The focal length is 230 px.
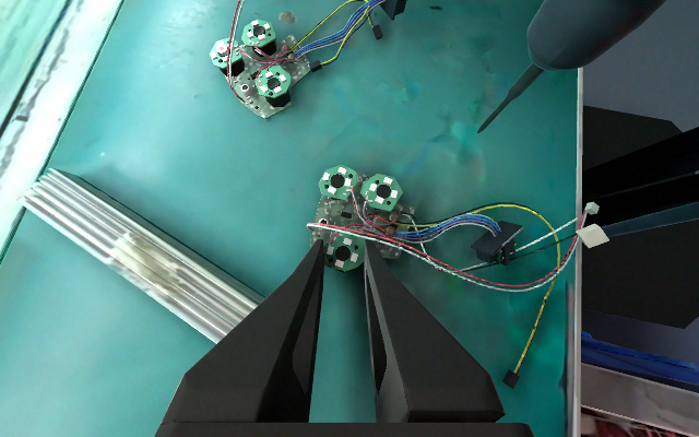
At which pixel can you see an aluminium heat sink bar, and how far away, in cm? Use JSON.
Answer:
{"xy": [143, 247], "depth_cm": 11.8}

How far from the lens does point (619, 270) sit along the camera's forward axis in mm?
623

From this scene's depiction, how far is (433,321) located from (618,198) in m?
0.792

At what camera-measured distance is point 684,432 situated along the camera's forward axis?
16.5 cm

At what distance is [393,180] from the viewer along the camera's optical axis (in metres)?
0.123

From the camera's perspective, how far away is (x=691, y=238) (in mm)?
642

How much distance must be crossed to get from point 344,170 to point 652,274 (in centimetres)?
97.0

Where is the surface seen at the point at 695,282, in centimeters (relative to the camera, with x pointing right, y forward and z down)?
(92.1, 62.0, 17.0)

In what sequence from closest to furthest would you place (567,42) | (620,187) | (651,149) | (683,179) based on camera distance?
1. (567,42)
2. (683,179)
3. (651,149)
4. (620,187)

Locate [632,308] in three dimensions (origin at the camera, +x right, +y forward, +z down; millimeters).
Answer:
(738, 606, 235)

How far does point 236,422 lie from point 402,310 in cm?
4.5

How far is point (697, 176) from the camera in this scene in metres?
0.430

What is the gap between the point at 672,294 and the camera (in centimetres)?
61.3

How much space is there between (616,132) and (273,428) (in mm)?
1089

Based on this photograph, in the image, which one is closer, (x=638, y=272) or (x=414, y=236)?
(x=414, y=236)

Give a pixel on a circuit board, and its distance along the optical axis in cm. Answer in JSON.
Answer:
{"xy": [288, 65], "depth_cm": 15.1}

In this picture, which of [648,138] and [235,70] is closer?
[235,70]

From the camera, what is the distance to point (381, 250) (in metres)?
0.127

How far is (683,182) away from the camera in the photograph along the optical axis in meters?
0.447
